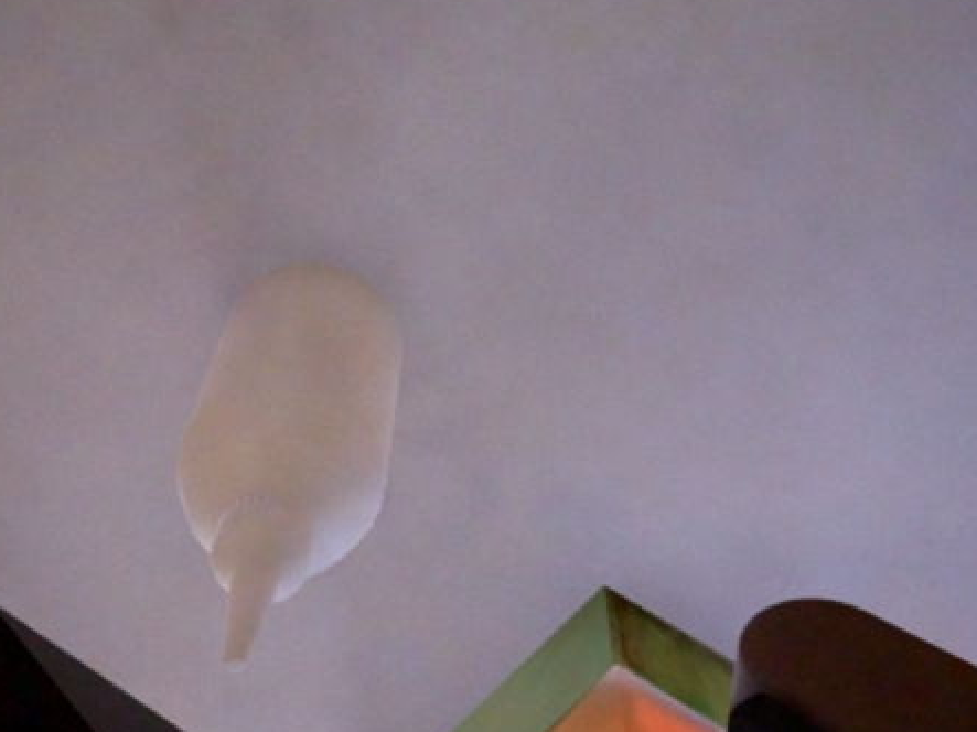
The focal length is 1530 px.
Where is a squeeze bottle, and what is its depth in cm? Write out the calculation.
Pixel: (334, 400)
Opposite edges: (200, 391), (390, 438)
Apparent size = √((390 - 200)² + (438 - 391)²) = 196 px
Physical size ≈ 3.5 cm
Distance = focal length · physical size / apparent size = 1530 · 3.5 / 196 = 27.3 cm
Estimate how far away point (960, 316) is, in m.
0.321
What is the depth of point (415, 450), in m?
0.337
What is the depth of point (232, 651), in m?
0.222
